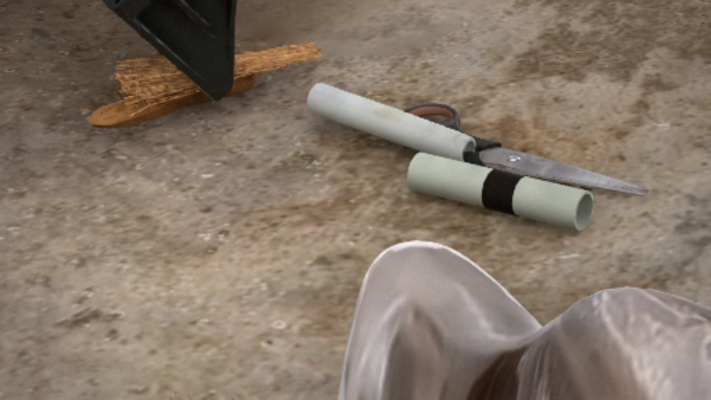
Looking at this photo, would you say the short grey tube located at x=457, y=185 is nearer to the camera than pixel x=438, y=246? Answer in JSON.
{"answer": false}
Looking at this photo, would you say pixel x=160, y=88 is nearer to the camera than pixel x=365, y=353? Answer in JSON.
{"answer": false}
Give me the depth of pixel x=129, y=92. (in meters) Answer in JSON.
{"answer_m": 1.041}
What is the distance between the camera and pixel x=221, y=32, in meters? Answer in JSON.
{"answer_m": 1.028}
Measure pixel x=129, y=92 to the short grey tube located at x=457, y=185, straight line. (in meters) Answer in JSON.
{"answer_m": 0.186}
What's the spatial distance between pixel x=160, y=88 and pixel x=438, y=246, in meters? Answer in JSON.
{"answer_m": 0.379}
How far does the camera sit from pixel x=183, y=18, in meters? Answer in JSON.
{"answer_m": 1.016}
